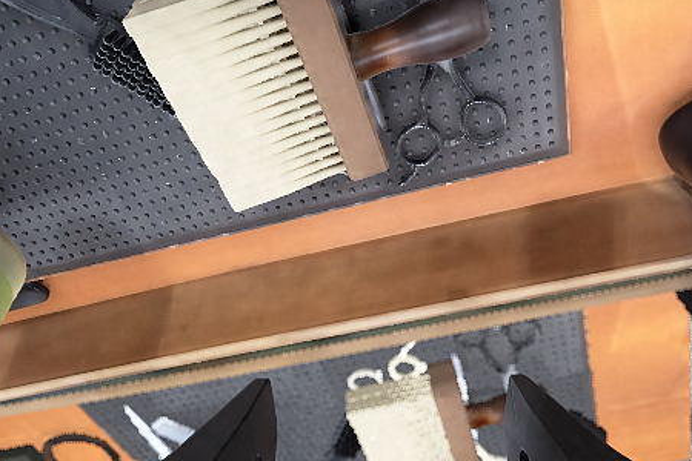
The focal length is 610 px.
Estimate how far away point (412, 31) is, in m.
0.272
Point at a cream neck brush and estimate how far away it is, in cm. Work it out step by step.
Location: (214, 49)
Edge pixels: (173, 107), (490, 24)
Apparent size = √((490 - 173)² + (107 - 24)²) = 328 px
Physical size ≈ 14.8 cm
Depth = focal length · physical size / apparent size = 610 · 14.8 / 328 = 27.5 cm
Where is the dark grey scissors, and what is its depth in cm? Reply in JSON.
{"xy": [460, 85], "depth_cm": 31.7}
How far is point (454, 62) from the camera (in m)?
0.310
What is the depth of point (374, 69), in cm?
28.3
